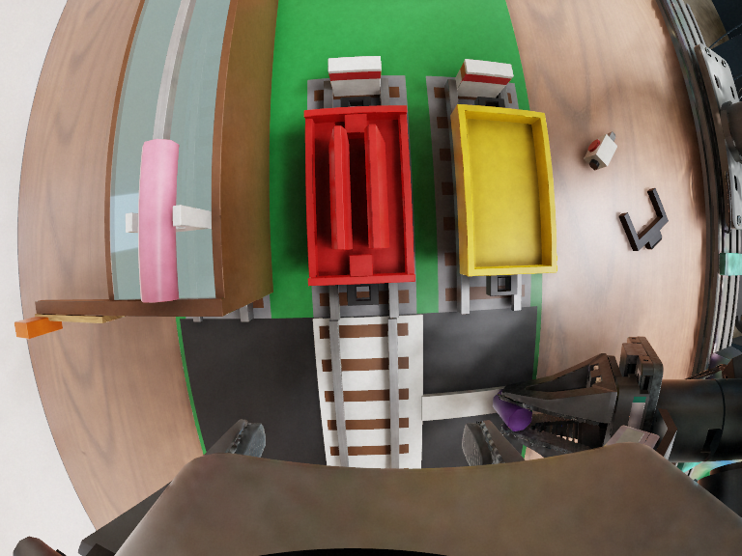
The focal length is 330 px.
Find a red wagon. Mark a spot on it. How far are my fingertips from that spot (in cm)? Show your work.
Where the fingertips would meet: at (362, 439), depth ≈ 11.6 cm
Red wagon: at (362, 171), depth ≈ 17.9 cm
Ahead = object depth − fingertip depth = 17.9 − 11.6 = 6.3 cm
Right of the fingertips ≈ -0.1 cm
Down from the fingertips ≈ -12.0 cm
Straight-line distance = √(ahead² + right² + down²) = √(6.3² + (-0.1)² + (-12.0)²) = 13.6 cm
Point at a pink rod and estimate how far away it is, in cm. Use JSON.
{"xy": [156, 181], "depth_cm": 10.9}
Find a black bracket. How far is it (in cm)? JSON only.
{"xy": [650, 231], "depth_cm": 21.5}
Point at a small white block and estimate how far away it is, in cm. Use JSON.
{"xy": [595, 157], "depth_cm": 20.4}
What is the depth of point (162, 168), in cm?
11.1
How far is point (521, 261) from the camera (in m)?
0.183
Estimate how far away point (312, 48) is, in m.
0.205
